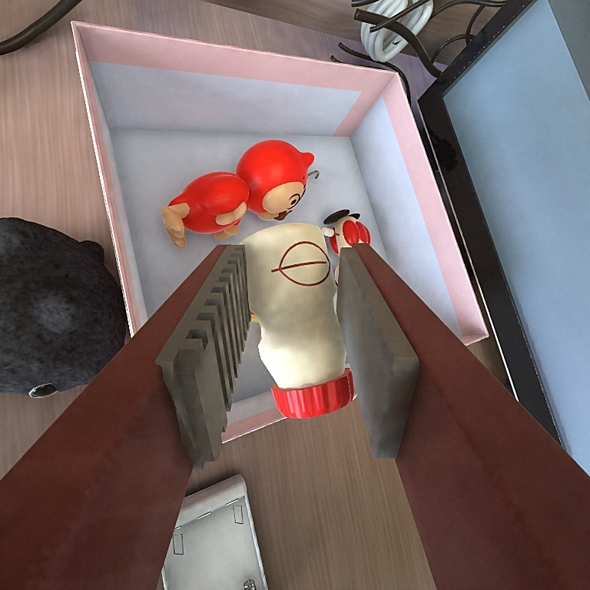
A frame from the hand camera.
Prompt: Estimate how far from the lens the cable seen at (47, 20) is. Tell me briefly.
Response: 17.7 centimeters, roughly.

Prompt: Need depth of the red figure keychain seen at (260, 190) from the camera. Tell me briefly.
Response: It's roughly 17.2 centimeters from the lens.

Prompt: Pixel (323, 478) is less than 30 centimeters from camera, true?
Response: yes

